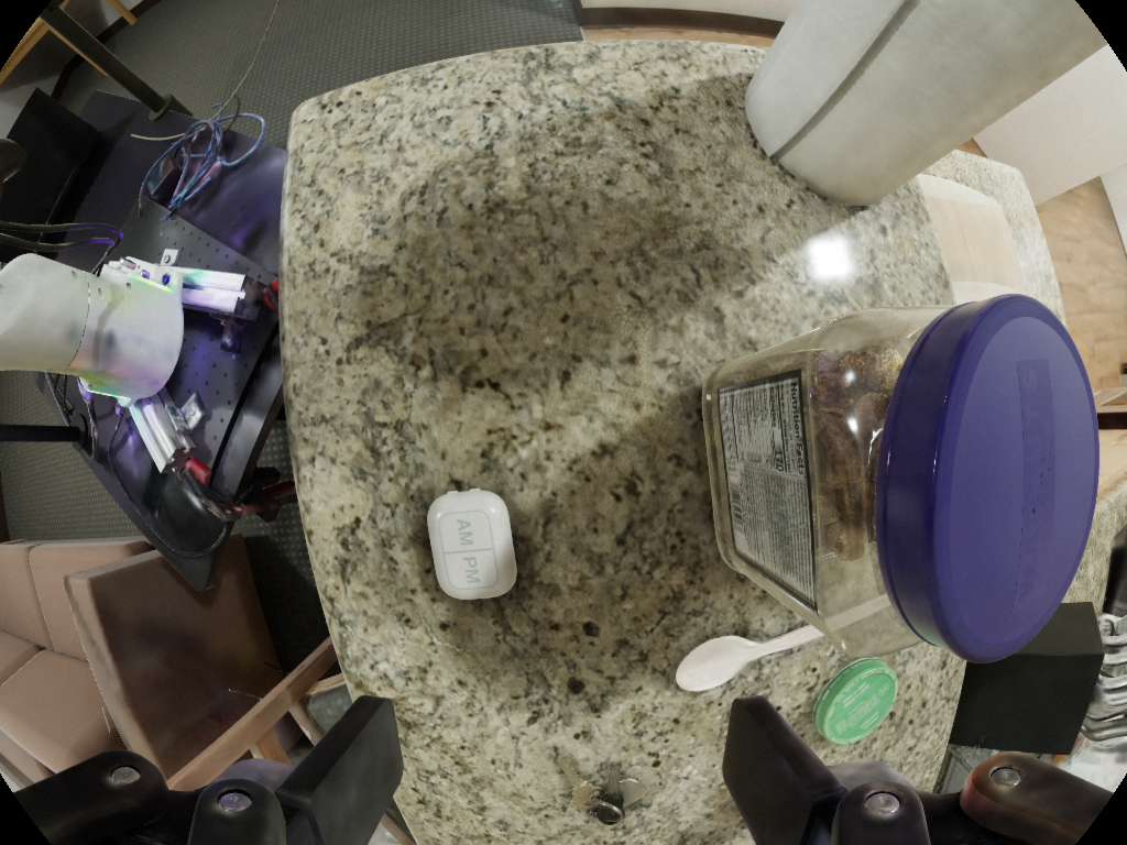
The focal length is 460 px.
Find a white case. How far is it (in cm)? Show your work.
Pixel: (474, 530)
Edge pixels: (432, 550), (511, 538)
Apparent span = √((511 − 432)² + (550 − 538)²) = 80 px
Actual span ≈ 4.3 cm
Distance = focal length × actual span / apparent span = 460 × 4.3 / 80 = 24.7 cm
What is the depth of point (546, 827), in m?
0.247
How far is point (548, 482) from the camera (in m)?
0.252
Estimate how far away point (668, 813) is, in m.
0.249
